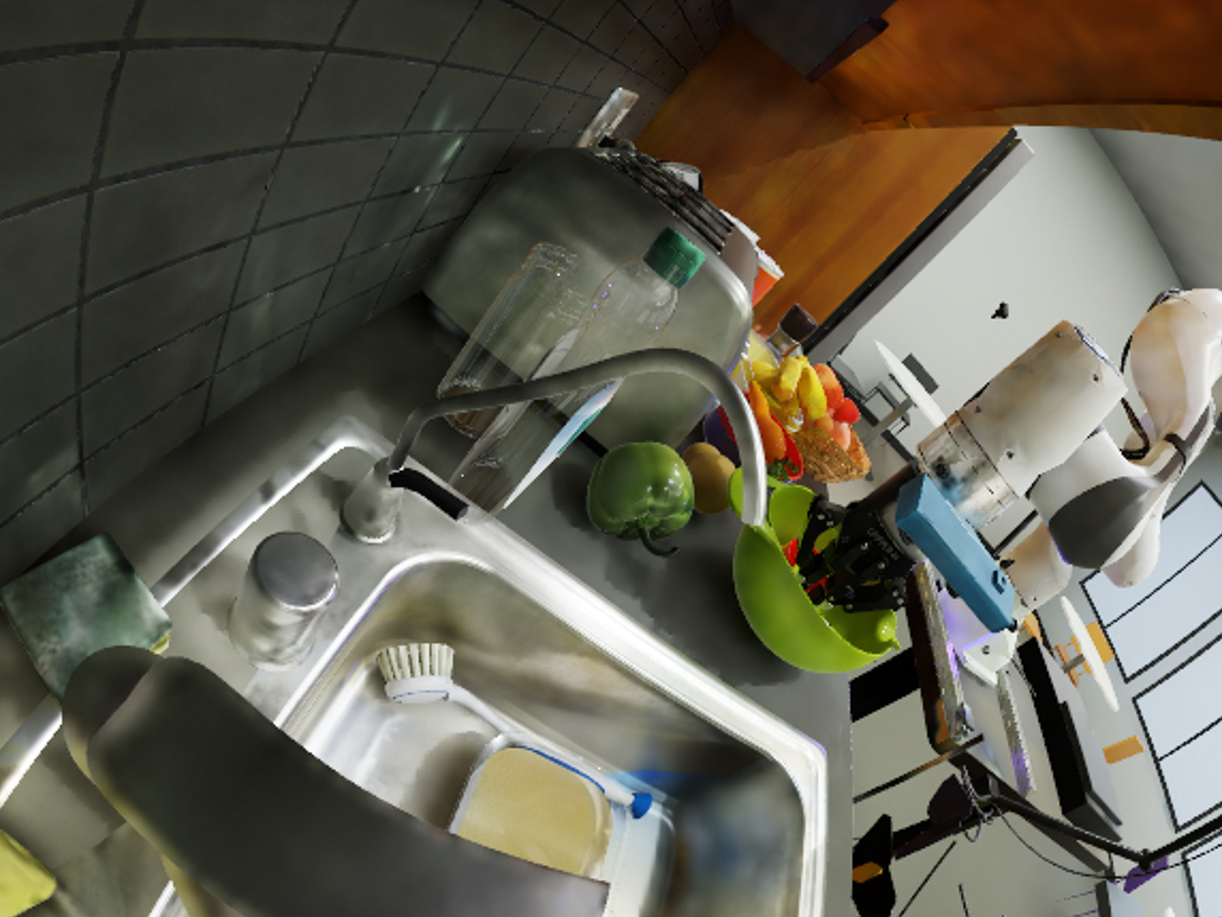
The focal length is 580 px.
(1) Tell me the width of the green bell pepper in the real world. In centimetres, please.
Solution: 8.3 centimetres.
